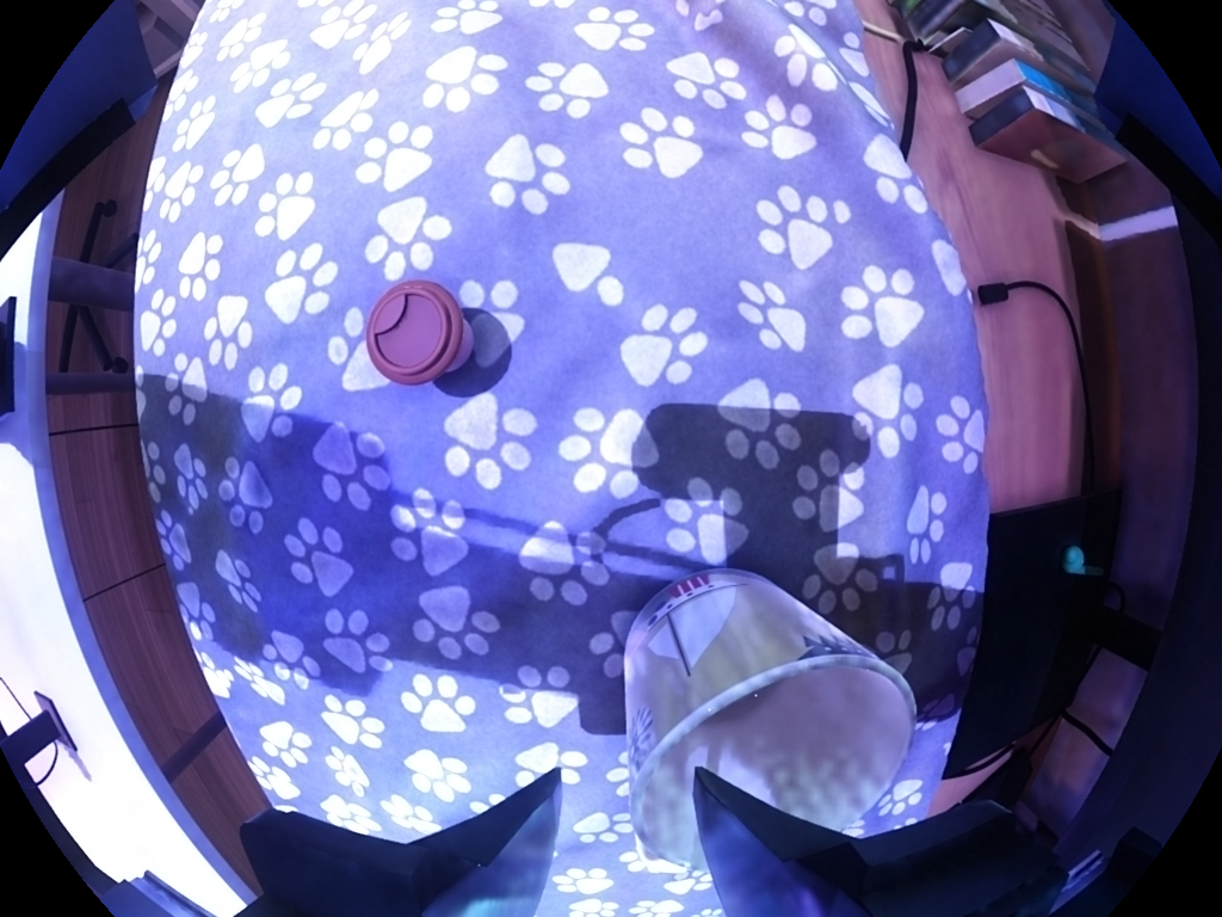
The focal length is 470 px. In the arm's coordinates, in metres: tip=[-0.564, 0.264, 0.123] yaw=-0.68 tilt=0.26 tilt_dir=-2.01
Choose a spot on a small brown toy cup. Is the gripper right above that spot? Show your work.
Small brown toy cup: at (413, 344)
Going straight down, the gripper lands at: (608, 646)
Gap right in the image ≈ -0.063 m
Gap up in the image ≈ 0.119 m
Image right, in the arm's axes = (cos(yaw), sin(yaw)) = (cos(-0.68), sin(-0.68)) = (0.778, -0.629)
Image up, in the arm's axes = (-sin(yaw), cos(yaw)) = (0.629, 0.778)
Move = gap right · image right + gap up · image up = -0.063 · (0.778, -0.629) + 0.119 · (0.629, 0.778) = (0.026, 0.132) m
Goal = tip + move = (-0.564, 0.264) + (0.026, 0.132) = (-0.538, 0.396) m
Length of the move = √(0.026² + 0.132²) = 0.135 m
Lined up (within 0.02 m)? 0.135 ≥ 0.02, so no
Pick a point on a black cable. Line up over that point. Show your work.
Black cable: at (912, 87)
Going straight down, the gripper lands at: (608, 646)
Gap right in the image ≈ 0.166 m
Gap up in the image ≈ 0.285 m
Image right, in the arm's axes = (cos(yaw), sin(yaw)) = (cos(-0.68), sin(-0.68)) = (0.778, -0.629)
Image up, in the arm's axes = (-sin(yaw), cos(yaw)) = (0.629, 0.778)
Move = gap right · image right + gap up · image up = 0.166 · (0.778, -0.629) + 0.285 · (0.629, 0.778) = (0.308, 0.117) m
Goal = tip + move = (-0.564, 0.264) + (0.308, 0.117) = (-0.256, 0.381) m
Length of the move = √(0.308² + 0.117²) = 0.329 m
Lined up to begin with (within 0.02 m)? 0.329 ≥ 0.02, so no
